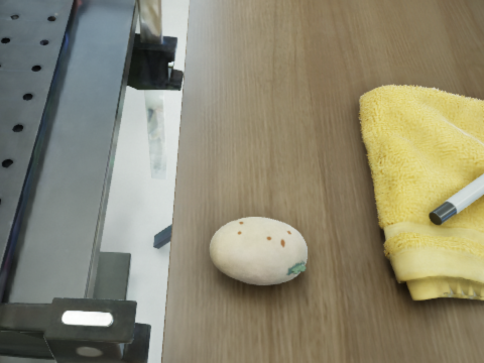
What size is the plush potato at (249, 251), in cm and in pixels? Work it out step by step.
Actual size ≈ 5.9 cm
Opposite edges: (209, 251), (307, 251)
Apparent size = 307 - 209 = 98 px
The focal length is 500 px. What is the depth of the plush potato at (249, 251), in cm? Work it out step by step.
Distance = focal length * actual size / apparent size = 500 * 5.9 / 98 = 30.1 cm
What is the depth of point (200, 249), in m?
0.33
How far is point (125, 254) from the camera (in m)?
1.02
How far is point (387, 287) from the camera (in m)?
0.32
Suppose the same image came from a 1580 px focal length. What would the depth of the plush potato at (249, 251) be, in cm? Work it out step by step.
Distance = focal length * actual size / apparent size = 1580 * 5.9 / 98 = 95.1 cm
